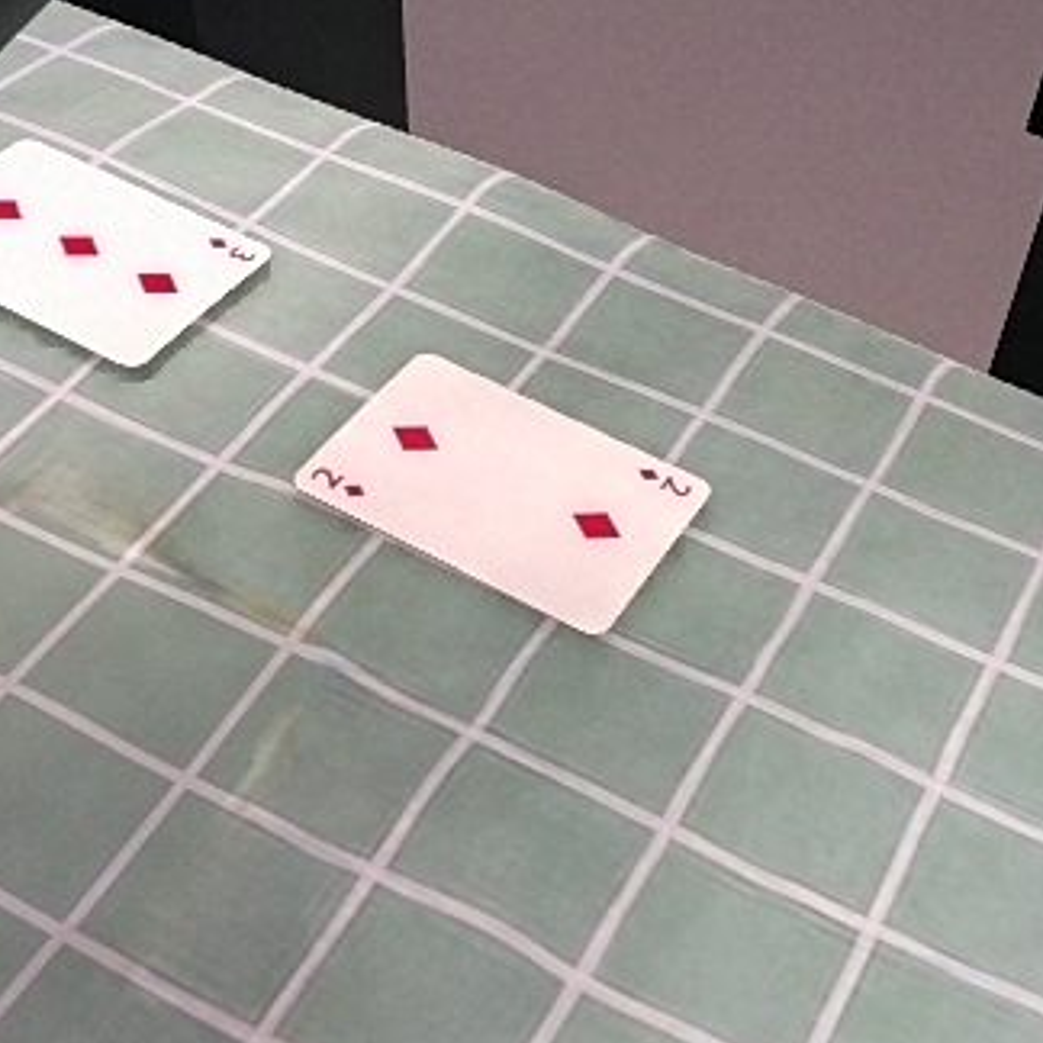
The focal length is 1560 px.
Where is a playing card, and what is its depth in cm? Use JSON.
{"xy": [564, 497], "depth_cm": 37.8}
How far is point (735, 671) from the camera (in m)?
0.353
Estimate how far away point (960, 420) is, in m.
0.417
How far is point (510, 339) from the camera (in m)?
0.418
